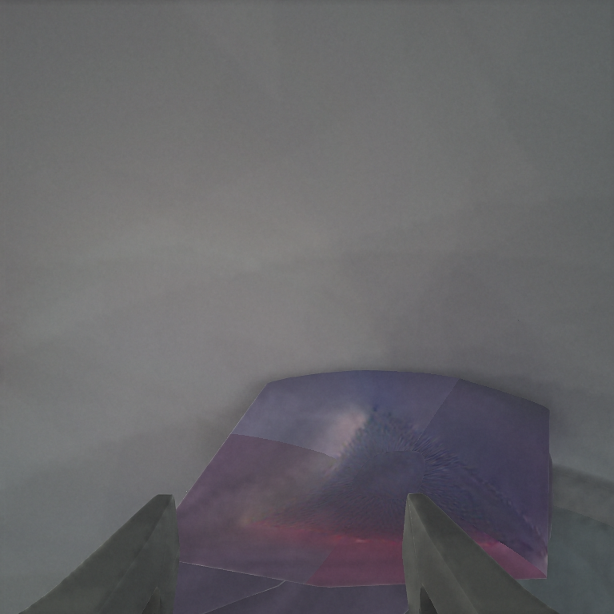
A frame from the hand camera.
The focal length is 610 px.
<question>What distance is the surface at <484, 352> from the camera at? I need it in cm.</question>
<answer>about 10.5 cm</answer>
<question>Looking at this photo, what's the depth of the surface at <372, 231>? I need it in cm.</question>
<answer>about 7.1 cm</answer>
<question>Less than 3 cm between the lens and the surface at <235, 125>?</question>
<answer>no</answer>
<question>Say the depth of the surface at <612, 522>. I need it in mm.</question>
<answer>about 178 mm</answer>
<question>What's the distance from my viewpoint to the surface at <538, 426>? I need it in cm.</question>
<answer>about 12.5 cm</answer>
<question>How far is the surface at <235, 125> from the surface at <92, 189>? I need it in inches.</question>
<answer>about 0.7 in</answer>
